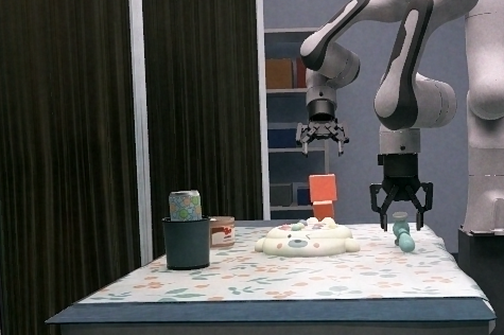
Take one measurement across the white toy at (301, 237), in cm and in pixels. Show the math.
Physical size: about 18.6 cm
Edges: (266, 237), (353, 237)
Size in the image = 353 - 266 = 87 px
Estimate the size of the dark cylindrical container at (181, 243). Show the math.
Physical size: about 9.2 cm
Edges: (186, 220), (189, 270)
Size in the image = sqrt((189 - 186)^2 + (270 - 220)^2) = 50 px
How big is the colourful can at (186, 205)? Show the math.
Physical size: about 5.6 cm
Edges: (169, 205), (200, 205)
Size in the image = 200 - 169 = 31 px
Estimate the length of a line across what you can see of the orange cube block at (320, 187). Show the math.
Physical size: about 6.6 cm
Edges: (309, 188), (335, 187)
Size in the image = sqrt((335 - 309)^2 + (188 - 187)^2) = 26 px
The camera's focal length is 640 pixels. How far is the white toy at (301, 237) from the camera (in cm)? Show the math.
Distance = focal length * physical size / size in the image = 640 * 18.6 / 87 = 136.8 cm
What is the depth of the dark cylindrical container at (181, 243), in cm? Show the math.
Distance = focal length * physical size / size in the image = 640 * 9.2 / 50 = 117.8 cm
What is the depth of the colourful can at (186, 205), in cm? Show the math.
Distance = focal length * physical size / size in the image = 640 * 5.6 / 31 = 115.6 cm
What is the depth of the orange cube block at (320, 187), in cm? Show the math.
Distance = focal length * physical size / size in the image = 640 * 6.6 / 26 = 162.5 cm
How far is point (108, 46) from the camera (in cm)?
182.1
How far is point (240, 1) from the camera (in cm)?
217.6
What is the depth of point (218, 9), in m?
2.12
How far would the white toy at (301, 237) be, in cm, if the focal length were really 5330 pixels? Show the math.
Distance = focal length * physical size / size in the image = 5330 * 18.6 / 87 = 1139.5 cm
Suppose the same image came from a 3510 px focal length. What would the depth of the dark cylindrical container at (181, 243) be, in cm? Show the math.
Distance = focal length * physical size / size in the image = 3510 * 9.2 / 50 = 645.8 cm
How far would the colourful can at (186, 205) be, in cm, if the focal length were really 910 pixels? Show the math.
Distance = focal length * physical size / size in the image = 910 * 5.6 / 31 = 164.4 cm
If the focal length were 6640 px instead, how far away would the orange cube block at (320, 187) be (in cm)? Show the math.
Distance = focal length * physical size / size in the image = 6640 * 6.6 / 26 = 1685.5 cm
